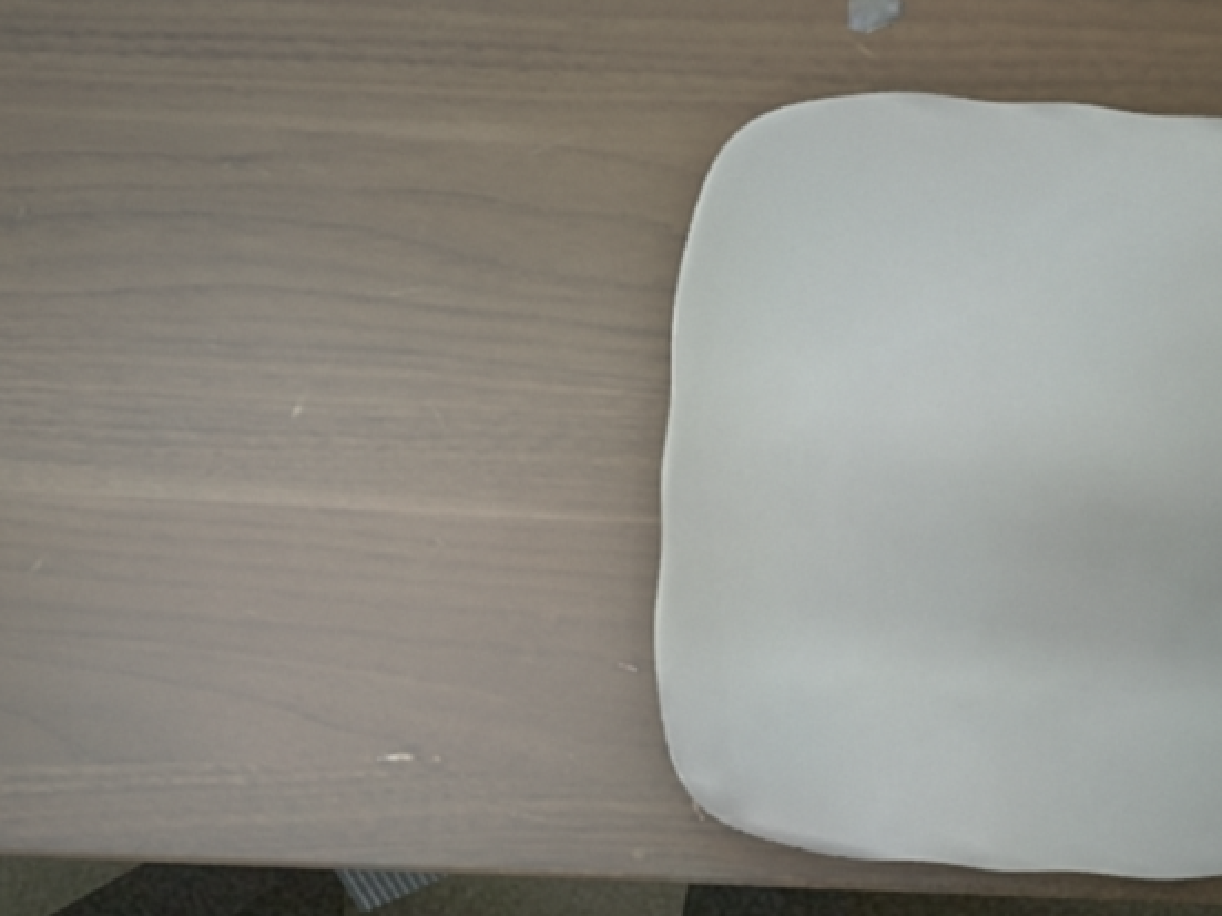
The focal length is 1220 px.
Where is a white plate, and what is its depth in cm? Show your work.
Position in the image: (1118, 491)
Edge pixels: (1006, 871), (1070, 102)
Size in the image = √((1070 - 1006)² + (871 - 102)²) = 772 px
Real size ≈ 21.6 cm
Depth = focal length · real size / size in the image = 1220 · 21.6 / 772 = 34.1 cm
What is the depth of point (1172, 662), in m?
0.36
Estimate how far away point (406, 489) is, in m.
0.36
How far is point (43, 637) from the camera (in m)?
0.36
